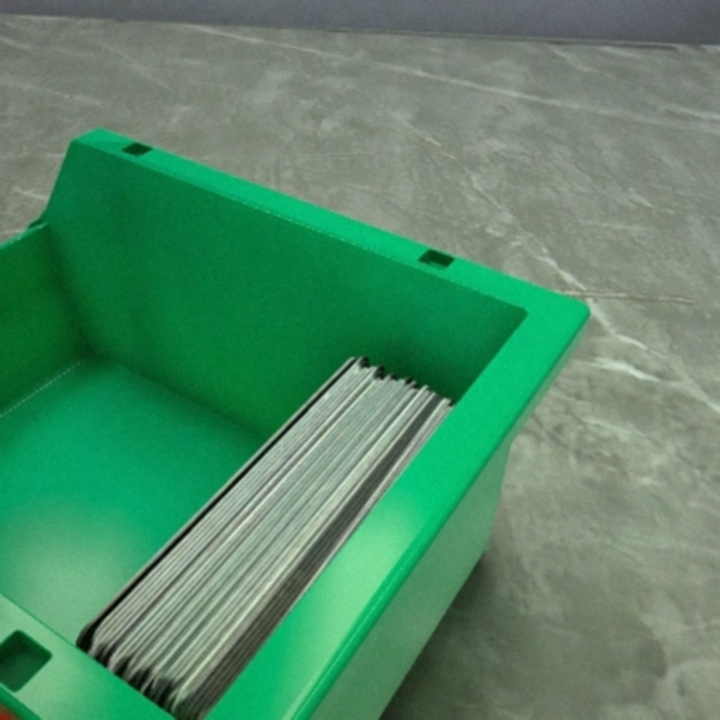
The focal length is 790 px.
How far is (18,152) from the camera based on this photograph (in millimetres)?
373

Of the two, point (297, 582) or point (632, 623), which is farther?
point (632, 623)

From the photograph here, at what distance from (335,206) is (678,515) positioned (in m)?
0.194

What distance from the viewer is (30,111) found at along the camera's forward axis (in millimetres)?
408

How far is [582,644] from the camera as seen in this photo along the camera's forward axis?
0.191 m

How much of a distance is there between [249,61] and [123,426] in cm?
30.8

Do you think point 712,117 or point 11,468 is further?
point 712,117

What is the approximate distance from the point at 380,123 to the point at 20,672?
35.5cm

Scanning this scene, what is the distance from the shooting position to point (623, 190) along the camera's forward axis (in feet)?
1.200

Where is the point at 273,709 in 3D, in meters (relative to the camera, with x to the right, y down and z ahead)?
(-0.010, 0.042, 0.096)

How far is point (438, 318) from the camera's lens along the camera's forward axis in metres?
0.173

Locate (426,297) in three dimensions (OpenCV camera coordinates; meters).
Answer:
(0.014, -0.014, 0.172)

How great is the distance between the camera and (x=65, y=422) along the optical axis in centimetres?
23.7

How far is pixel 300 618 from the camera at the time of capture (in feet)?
0.345

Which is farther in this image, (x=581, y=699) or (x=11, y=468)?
(x=11, y=468)

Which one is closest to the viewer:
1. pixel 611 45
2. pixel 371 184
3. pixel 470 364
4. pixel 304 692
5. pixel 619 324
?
pixel 304 692

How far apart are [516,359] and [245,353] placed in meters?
0.093

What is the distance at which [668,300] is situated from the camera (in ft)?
0.987

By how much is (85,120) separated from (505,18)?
30.9 centimetres

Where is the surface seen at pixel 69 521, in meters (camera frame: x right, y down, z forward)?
(-0.077, 0.043, 0.210)

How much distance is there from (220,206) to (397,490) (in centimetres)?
9.9

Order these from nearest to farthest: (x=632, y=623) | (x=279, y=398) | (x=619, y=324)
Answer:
1. (x=632, y=623)
2. (x=279, y=398)
3. (x=619, y=324)

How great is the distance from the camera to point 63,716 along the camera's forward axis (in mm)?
94
